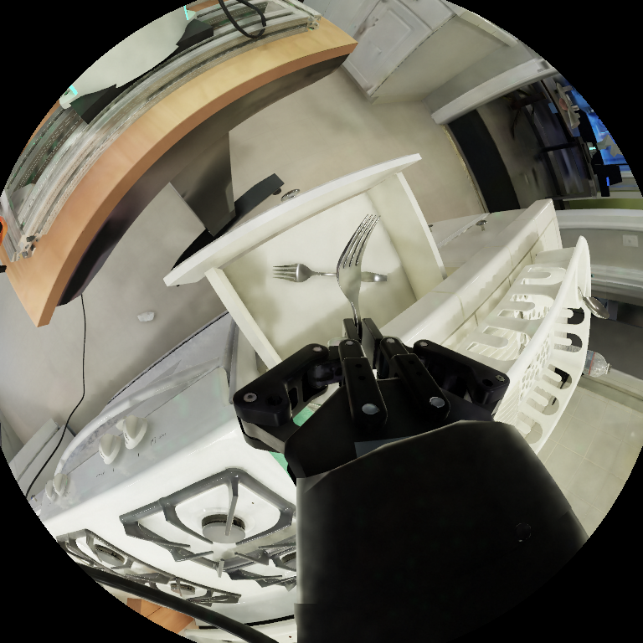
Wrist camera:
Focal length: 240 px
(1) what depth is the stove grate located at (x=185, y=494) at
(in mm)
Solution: Somewhere near 195 mm.
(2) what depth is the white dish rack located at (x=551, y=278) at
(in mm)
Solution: Somewhere near 254 mm.
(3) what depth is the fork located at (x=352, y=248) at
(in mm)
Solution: Somewhere near 146 mm.
